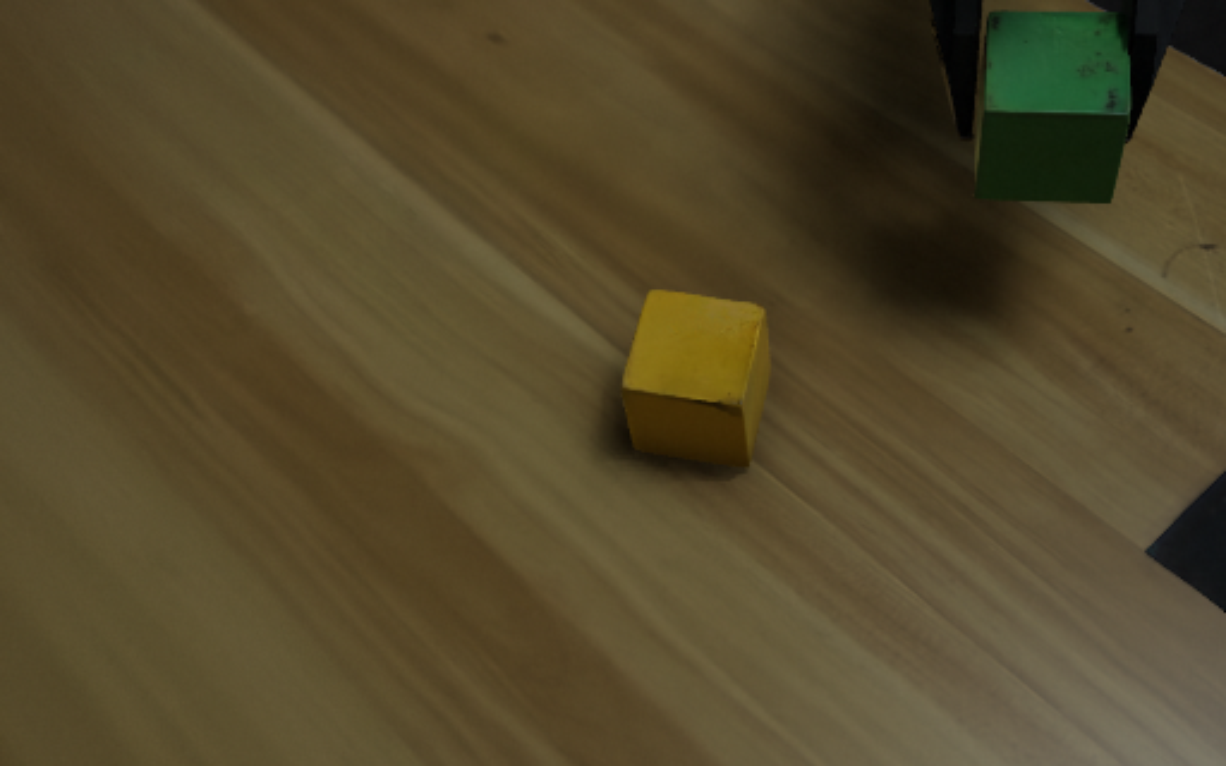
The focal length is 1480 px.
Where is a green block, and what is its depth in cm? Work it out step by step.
Location: (1030, 116)
Edge pixels: (1051, 200), (1054, 12)
Size in pixels = √((1054 − 1051)² + (200 − 12)²) = 188 px
True size ≈ 5.4 cm
Depth = focal length × true size / size in pixels = 1480 × 5.4 / 188 = 42.5 cm
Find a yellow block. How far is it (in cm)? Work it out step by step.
Location: (669, 405)
Edge pixels: (683, 457), (709, 296)
Size in pixels = √((709 − 683)² + (457 − 296)²) = 163 px
True size ≈ 5.3 cm
Depth = focal length × true size / size in pixels = 1480 × 5.3 / 163 = 48.1 cm
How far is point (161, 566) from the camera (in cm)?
48.7
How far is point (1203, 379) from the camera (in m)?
0.473
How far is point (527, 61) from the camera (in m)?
0.589
